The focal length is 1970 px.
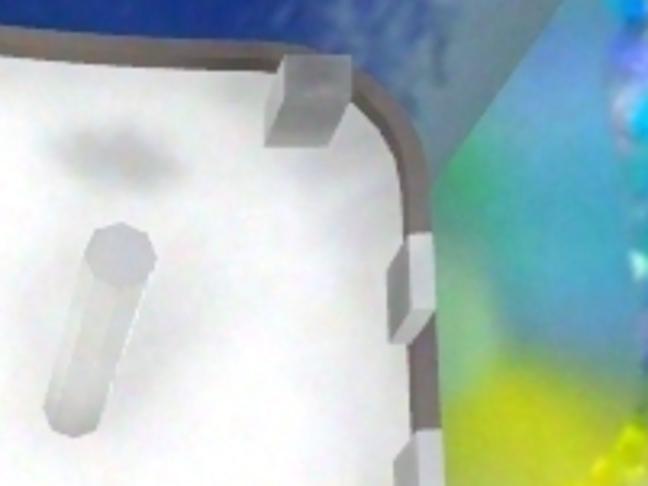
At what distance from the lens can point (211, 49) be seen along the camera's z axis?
15.8 cm

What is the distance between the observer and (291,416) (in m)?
0.15

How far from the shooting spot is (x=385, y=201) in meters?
0.15

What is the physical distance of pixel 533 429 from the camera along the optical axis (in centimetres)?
19.2

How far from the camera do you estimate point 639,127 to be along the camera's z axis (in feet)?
0.66

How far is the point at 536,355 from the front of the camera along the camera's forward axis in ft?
0.64

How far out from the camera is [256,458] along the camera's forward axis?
0.14 m

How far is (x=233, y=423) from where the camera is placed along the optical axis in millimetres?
146

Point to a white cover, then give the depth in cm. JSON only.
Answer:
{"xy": [78, 413], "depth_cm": 13.9}
